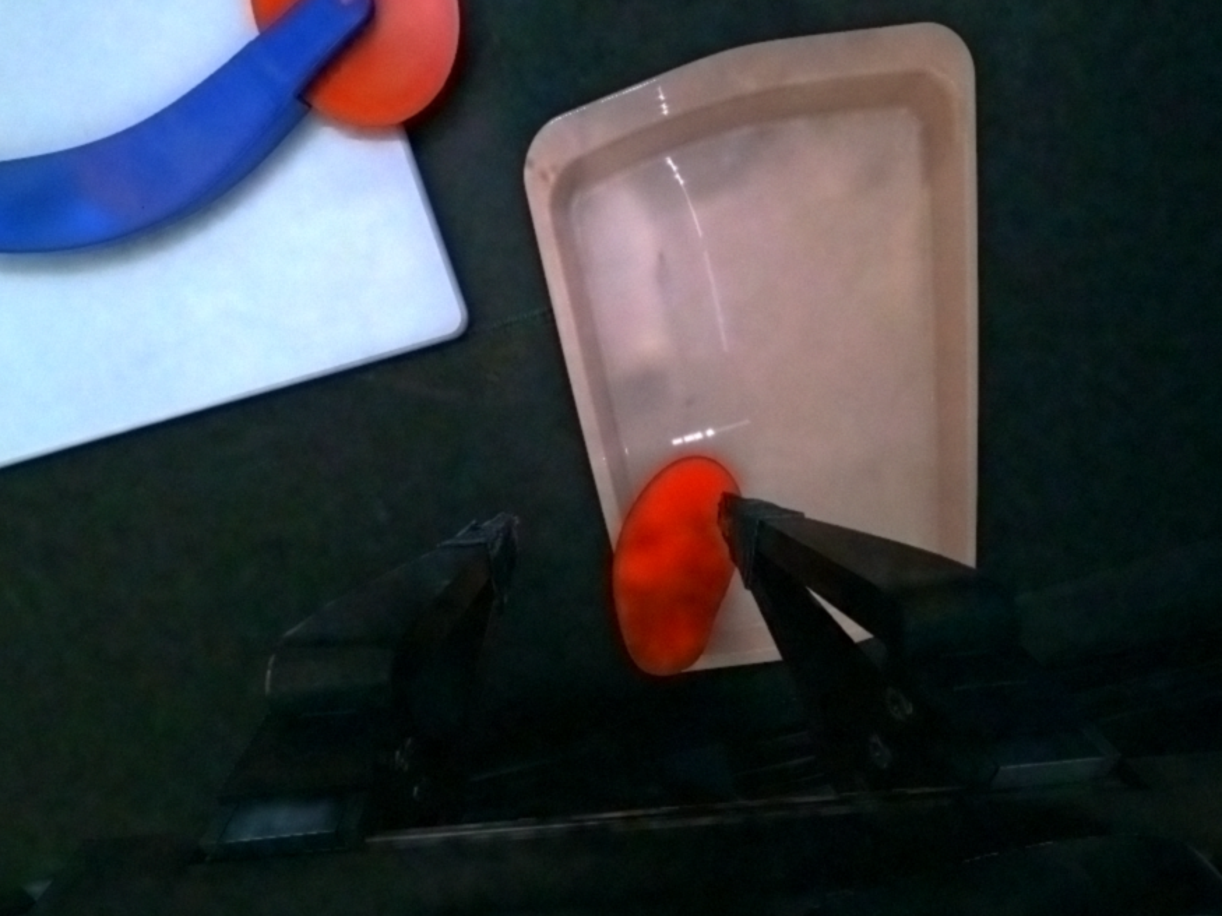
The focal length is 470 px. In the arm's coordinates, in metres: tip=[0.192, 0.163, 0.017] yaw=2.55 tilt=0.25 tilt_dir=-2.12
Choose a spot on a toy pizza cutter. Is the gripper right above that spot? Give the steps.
Toy pizza cutter: pixel (362, 57)
Where the gripper would land: (613, 475)
Error right in the image ≈ -0.071 m
Error up in the image ≈ 0.136 m
Image right, in the arm's axes = (cos(yaw), sin(yaw)) = (cos(2.55), sin(2.55)) = (-0.830, 0.558)
Image up, in the arm's axes = (-sin(yaw), cos(yaw)) = (-0.558, -0.830)
Move = error right × image right + error up × image up = -0.071 × (-0.830, 0.558) + 0.136 × (-0.558, -0.830) = (-0.017, -0.152) m
Target = tip + move = (0.192, 0.163) + (-0.017, -0.152) = (0.175, 0.011) m
Length of the move = √((-0.017)² + (-0.152)²) = 0.153 m
Lined up (within 0.02 m)? 0.153 ≥ 0.02, so no
